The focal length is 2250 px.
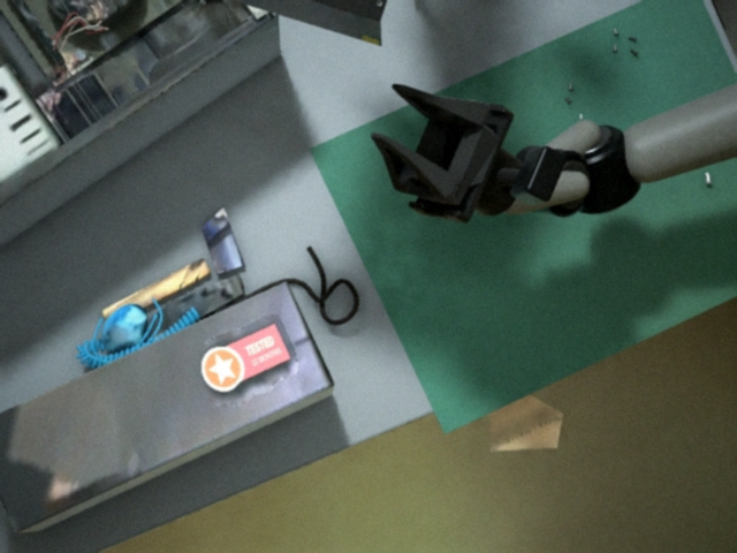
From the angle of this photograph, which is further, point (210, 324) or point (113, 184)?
point (113, 184)

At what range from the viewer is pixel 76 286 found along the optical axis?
6.850ft

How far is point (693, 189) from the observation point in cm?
211.2

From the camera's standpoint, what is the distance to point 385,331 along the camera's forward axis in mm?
2092

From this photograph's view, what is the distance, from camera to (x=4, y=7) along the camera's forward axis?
6.865ft

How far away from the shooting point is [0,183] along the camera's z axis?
6.354ft

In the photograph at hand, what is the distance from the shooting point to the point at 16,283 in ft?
6.846

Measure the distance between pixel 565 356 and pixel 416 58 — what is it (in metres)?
0.314

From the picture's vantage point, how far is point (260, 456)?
2077mm

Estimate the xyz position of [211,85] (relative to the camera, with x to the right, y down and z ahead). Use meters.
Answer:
(-0.142, -0.173, 2.036)

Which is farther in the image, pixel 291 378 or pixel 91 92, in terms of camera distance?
pixel 91 92

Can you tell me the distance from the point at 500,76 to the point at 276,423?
1.270 feet

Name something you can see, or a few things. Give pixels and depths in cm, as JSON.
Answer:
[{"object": "dark cable", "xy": [310, 293], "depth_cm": 208.5}, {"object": "dark grey box", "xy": [62, 463], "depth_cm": 191.6}]

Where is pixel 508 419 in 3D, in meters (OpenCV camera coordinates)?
(0.132, 0.136, 2.128)

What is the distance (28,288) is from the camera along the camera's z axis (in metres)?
2.086

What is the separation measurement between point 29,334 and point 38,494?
0.712 feet

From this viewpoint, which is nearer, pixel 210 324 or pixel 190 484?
pixel 210 324

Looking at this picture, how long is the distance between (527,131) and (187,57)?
327mm
